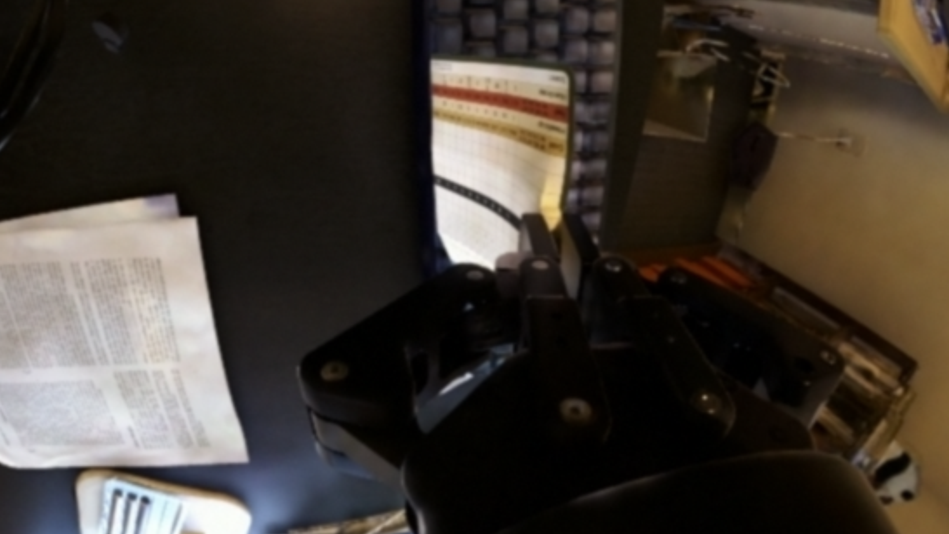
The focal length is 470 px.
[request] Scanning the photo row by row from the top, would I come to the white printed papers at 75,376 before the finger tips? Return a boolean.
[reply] false
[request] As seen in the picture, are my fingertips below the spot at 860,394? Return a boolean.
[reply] false
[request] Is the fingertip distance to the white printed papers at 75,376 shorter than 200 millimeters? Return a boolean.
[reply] false
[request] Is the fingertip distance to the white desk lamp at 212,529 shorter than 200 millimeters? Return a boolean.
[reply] false
